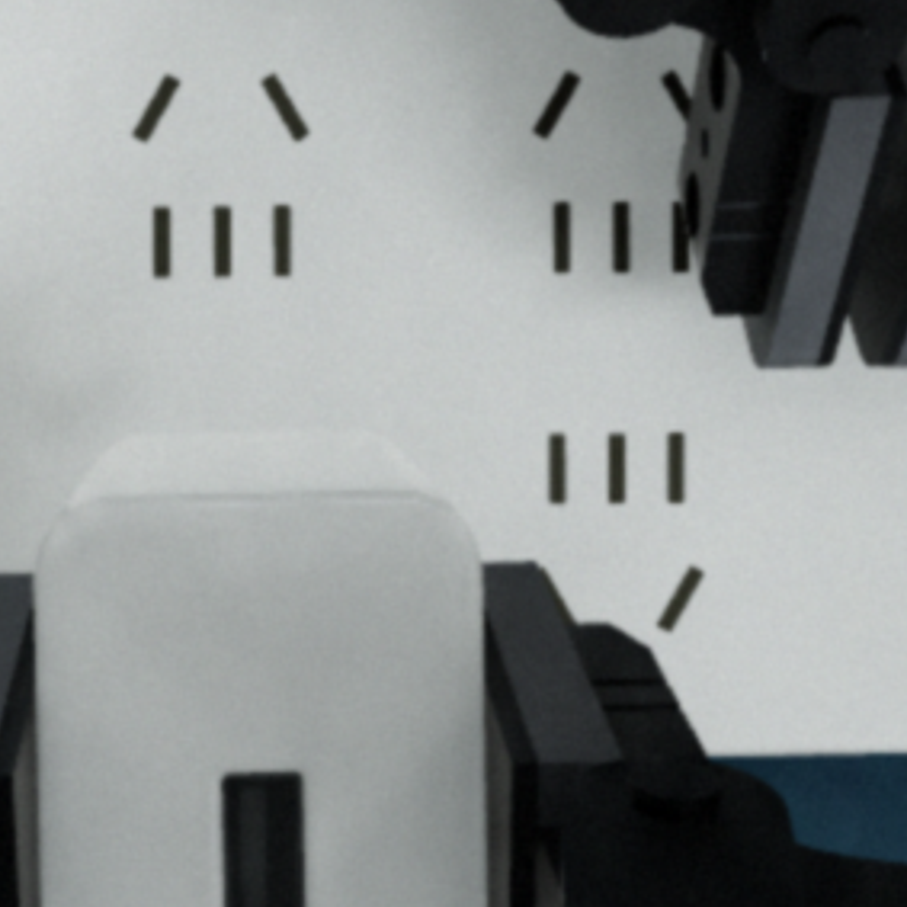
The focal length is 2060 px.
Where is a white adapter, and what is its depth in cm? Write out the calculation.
Pixel: (200, 905)
Edges: (38, 774), (483, 767)
Apparent size = √((483 − 38)² + (774 − 767)²) = 445 px
Actual size ≈ 2.8 cm
Depth = focal length × actual size / apparent size = 2060 × 2.8 / 445 = 13.0 cm
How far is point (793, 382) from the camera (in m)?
0.227
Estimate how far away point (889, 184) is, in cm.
20.0
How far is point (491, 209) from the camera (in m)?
0.225
